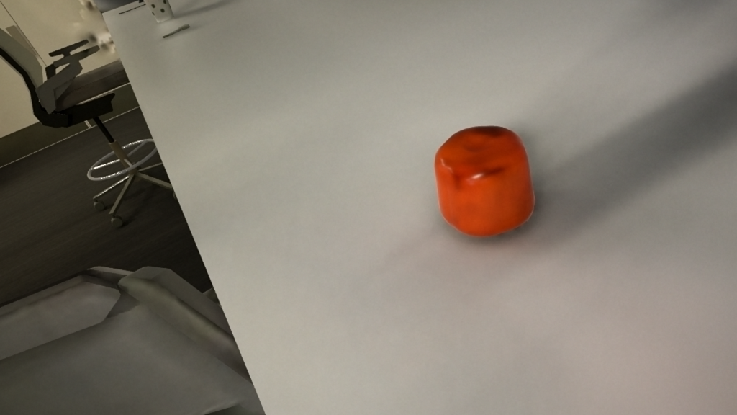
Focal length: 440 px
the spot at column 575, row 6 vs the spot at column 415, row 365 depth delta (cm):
30.5
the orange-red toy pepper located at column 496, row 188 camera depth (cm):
21.9
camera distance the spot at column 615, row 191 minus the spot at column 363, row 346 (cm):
3.6
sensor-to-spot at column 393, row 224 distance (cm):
27.5
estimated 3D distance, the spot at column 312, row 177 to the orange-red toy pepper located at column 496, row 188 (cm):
17.1
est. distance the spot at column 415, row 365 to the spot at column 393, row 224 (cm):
10.1
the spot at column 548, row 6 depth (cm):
52.0
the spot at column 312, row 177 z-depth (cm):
35.0
